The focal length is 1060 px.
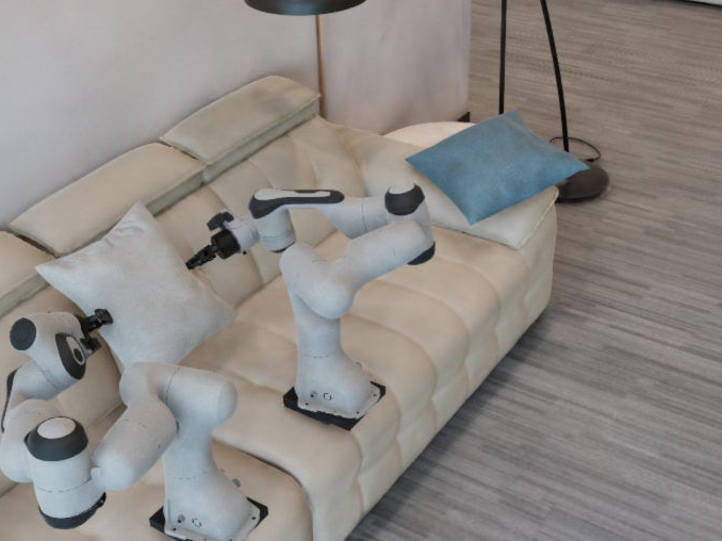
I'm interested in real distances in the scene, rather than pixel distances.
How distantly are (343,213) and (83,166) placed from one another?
79.8cm

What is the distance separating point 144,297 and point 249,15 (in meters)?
1.252

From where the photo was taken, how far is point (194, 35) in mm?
3267

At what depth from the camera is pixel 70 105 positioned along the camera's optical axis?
2.916 m

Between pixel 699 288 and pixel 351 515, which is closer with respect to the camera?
pixel 351 515

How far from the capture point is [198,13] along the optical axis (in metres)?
3.254

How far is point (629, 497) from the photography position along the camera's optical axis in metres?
3.006

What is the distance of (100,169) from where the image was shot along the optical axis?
118.54 inches

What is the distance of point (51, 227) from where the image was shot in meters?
2.781

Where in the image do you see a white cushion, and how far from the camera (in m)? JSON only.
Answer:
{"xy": [153, 284], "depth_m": 2.654}

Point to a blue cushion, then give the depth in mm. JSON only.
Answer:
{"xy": [491, 158], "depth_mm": 3352}

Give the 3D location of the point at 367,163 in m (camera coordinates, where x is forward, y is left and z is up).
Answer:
(3.660, -0.024, 0.370)

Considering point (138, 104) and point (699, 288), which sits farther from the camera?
point (699, 288)

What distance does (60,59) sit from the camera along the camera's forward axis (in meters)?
2.835

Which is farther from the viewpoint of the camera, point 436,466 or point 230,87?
point 230,87

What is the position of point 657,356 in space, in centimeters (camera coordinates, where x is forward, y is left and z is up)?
(354.6, -98.2, -28.4)

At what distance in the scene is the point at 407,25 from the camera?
436.0 centimetres

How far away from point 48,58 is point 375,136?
4.322ft

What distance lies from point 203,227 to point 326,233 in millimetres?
519
